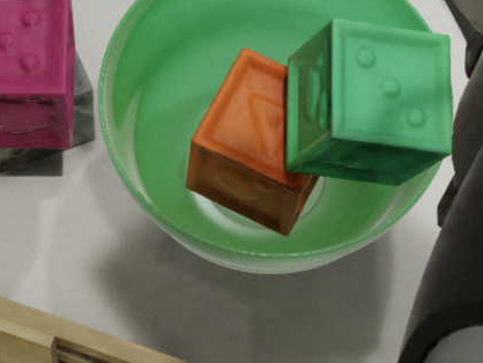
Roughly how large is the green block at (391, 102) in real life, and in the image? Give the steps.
Physical span ≈ 7.5 cm
Edges: (286, 102), (451, 102)
Span in pixels = 451 − 286 = 165 px
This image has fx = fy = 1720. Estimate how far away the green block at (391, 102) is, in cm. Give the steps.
Depth = focal length × physical span / span in pixels = 1720 × 7.5 / 165 = 78.2 cm
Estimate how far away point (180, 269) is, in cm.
79.5
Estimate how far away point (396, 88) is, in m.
0.718
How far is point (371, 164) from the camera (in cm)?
74.1
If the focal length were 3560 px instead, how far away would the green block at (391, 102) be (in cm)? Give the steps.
Depth = focal length × physical span / span in pixels = 3560 × 7.5 / 165 = 161.8 cm
